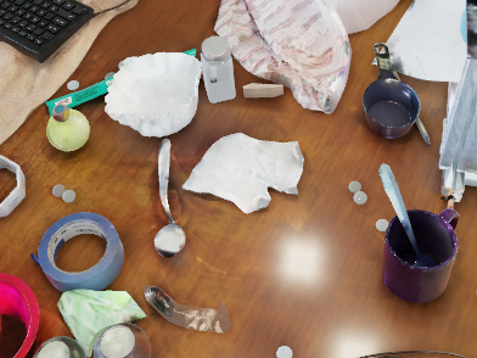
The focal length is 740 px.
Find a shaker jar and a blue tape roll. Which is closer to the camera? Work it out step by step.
Shaker jar: at (218, 74), depth ≈ 112.1 cm
Blue tape roll: at (108, 268), depth ≈ 97.0 cm
Comparison: 97.0 < 112.1
Closer to the camera: blue tape roll
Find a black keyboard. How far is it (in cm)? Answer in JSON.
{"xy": [3, 3], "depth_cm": 130.4}
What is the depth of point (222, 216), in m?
1.044
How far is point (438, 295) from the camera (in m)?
0.942
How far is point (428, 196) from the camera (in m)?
1.042
